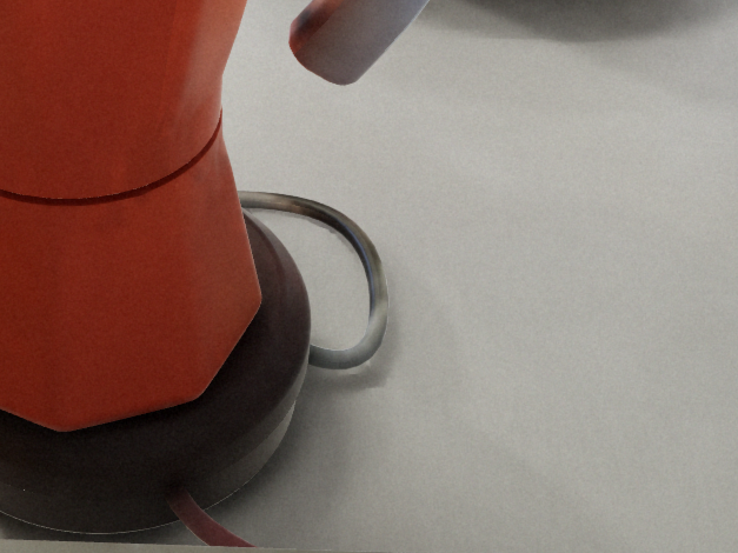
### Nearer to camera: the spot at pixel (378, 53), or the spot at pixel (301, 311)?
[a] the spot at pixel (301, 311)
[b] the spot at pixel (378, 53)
[b]

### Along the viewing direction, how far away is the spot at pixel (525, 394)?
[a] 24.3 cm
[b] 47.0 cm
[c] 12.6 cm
[b]

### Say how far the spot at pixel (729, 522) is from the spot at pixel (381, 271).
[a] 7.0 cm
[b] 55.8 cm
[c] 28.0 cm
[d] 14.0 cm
[d]

